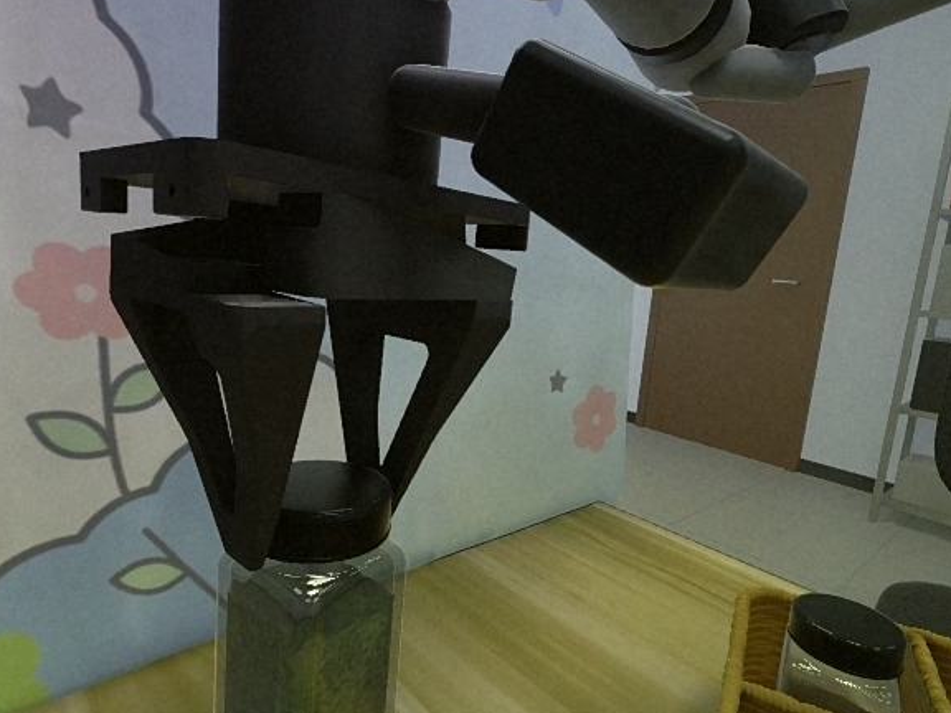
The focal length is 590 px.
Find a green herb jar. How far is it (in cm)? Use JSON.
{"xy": [281, 694], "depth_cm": 15.4}
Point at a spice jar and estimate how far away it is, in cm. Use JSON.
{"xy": [803, 680], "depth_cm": 24.9}
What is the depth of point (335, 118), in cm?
12.8
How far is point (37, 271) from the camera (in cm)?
29.9
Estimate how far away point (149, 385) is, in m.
0.34
